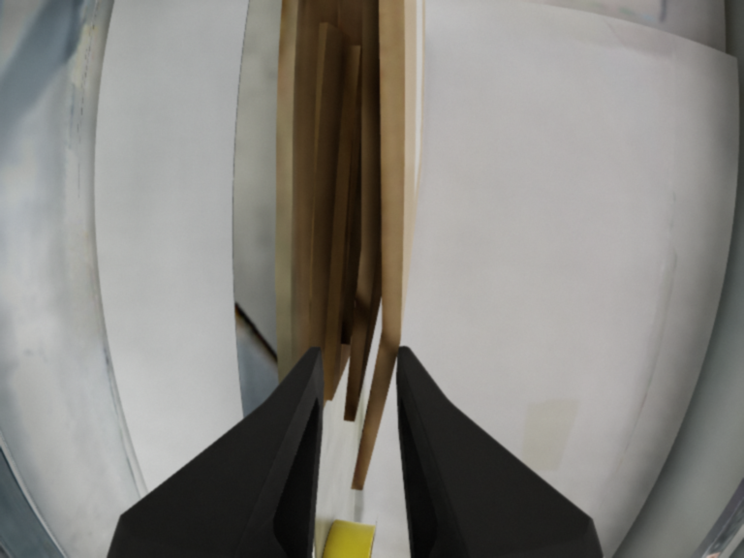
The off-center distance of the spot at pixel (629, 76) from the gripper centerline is 25.1 centimeters right.
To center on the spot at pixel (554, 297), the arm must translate right.
